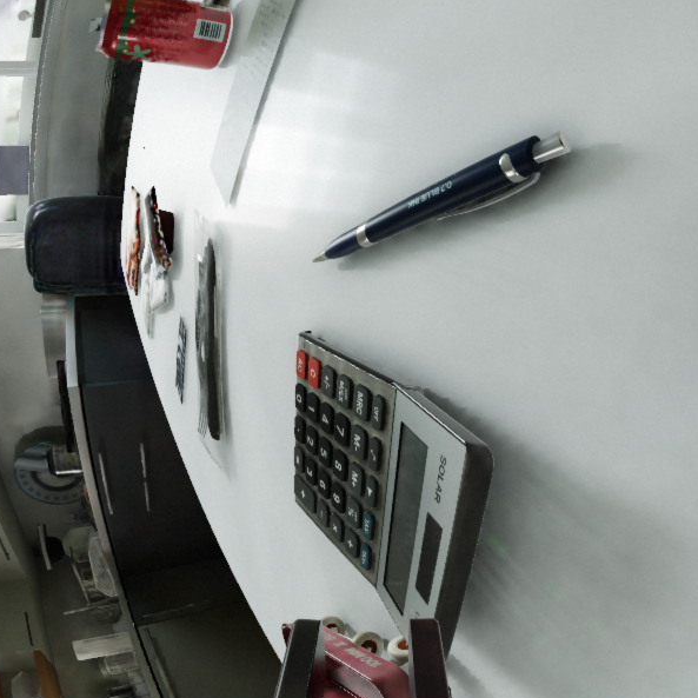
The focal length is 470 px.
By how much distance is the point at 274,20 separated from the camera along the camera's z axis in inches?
10.62

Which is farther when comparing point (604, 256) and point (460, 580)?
point (460, 580)

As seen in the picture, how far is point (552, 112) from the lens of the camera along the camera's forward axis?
12.0 centimetres

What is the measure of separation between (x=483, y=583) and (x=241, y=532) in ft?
0.985

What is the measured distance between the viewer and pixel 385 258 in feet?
0.644

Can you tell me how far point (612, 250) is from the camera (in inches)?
4.40

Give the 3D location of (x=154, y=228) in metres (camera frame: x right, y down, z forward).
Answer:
(-0.235, -0.140, 0.514)

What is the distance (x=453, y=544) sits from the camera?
0.132 metres

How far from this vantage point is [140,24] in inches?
11.79

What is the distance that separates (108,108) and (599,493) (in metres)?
1.757

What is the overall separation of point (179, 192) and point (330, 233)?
0.356 metres

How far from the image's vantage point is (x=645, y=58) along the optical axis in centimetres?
9.1

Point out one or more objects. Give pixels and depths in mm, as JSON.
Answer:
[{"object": "dark blue pen", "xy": [469, 183], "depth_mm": 138}, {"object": "long white receipt", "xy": [272, 8], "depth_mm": 274}, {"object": "calculator", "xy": [373, 427], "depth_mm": 182}, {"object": "red soda can", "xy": [191, 24], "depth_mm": 321}]

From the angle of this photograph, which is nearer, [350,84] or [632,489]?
[632,489]

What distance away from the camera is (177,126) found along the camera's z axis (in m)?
0.522

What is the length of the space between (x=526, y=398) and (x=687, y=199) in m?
0.079

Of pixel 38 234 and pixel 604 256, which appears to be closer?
pixel 604 256

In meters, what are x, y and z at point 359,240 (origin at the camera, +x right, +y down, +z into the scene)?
(0.004, -0.046, 0.193)
